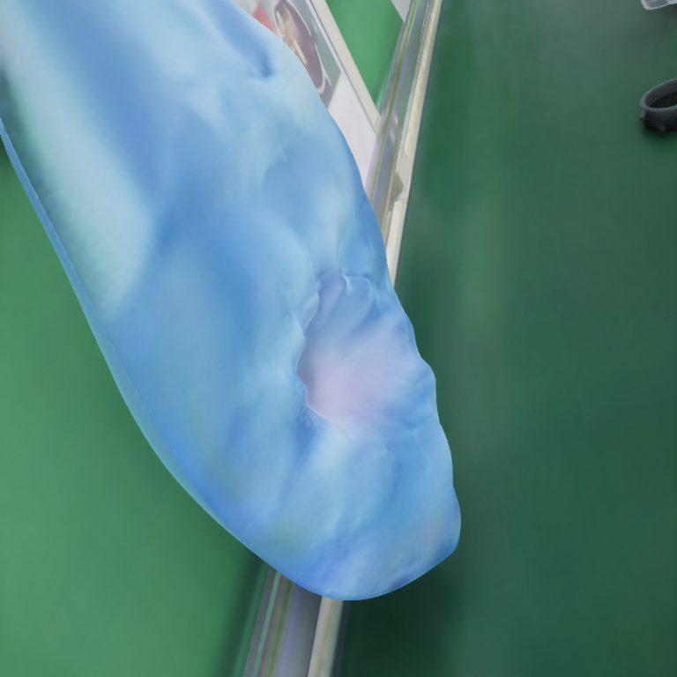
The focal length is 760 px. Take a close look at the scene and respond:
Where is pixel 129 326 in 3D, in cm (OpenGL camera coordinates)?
(-5.2, 0.3, -19.0)

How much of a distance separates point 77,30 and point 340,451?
0.477 feet

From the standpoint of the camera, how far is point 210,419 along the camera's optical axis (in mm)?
211

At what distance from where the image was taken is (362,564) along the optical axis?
25.5cm

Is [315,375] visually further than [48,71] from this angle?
Yes

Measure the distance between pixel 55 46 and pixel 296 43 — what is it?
0.349 m

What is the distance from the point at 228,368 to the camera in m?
0.214

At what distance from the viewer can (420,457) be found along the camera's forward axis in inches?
10.56

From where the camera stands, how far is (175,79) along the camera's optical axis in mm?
218

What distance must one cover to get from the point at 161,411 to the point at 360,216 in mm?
109

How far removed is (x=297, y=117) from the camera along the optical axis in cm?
24.9

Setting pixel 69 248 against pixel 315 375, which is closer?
pixel 69 248

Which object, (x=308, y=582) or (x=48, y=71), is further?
(x=308, y=582)

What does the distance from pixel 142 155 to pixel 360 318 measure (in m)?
0.098

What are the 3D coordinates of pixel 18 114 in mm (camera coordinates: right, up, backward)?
(-76, 53, -180)

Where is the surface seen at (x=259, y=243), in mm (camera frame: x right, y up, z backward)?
(-23, 28, -226)

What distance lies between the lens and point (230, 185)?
0.224 m

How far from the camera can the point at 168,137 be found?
21.0 cm

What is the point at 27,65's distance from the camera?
18.4cm

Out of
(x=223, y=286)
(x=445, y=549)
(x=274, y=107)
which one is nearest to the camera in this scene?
(x=223, y=286)

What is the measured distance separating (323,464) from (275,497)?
0.79 inches

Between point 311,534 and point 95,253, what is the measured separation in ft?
0.365

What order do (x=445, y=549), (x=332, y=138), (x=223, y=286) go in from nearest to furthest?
(x=223, y=286), (x=332, y=138), (x=445, y=549)
